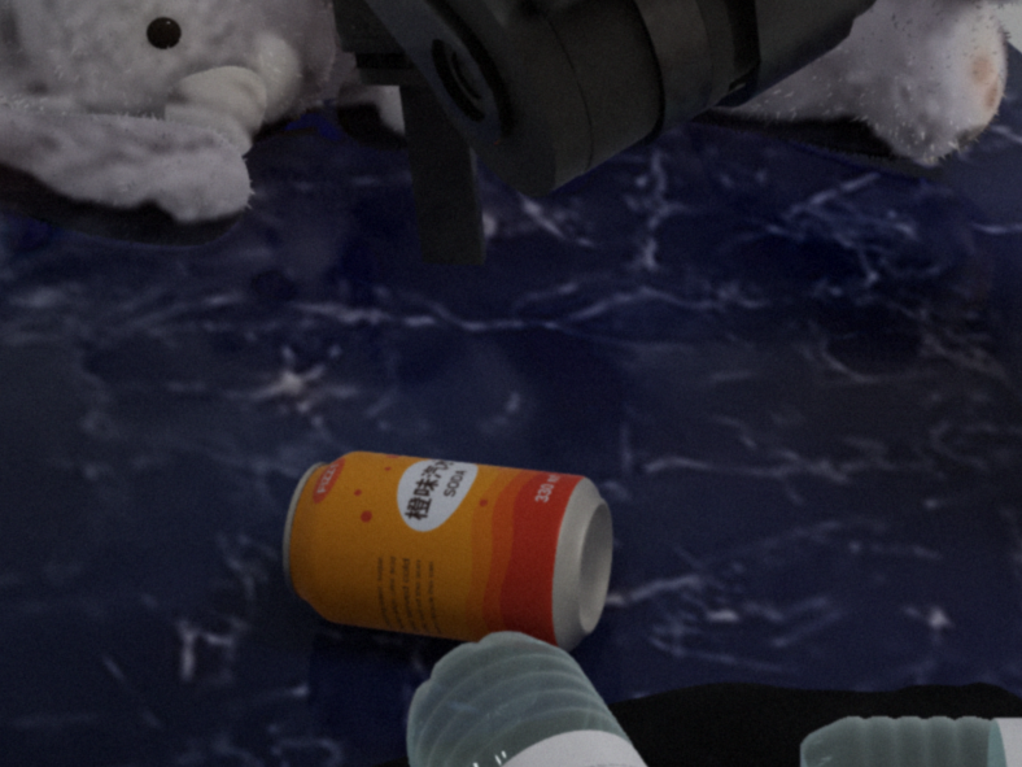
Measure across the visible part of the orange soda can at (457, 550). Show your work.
Actual size ≈ 12.6 cm
Edge pixels: (284, 531), (610, 568)
Size in pixels = √((610 − 284)² + (568 − 531)²) = 328 px
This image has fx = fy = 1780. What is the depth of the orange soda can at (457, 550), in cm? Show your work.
Depth = focal length × actual size / size in pixels = 1780 × 12.6 / 328 = 68.4 cm
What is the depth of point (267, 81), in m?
1.017
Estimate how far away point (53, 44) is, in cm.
97.4
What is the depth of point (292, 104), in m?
1.047
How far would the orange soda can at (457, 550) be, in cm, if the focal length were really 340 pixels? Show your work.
Depth = focal length × actual size / size in pixels = 340 × 12.6 / 328 = 13.1 cm
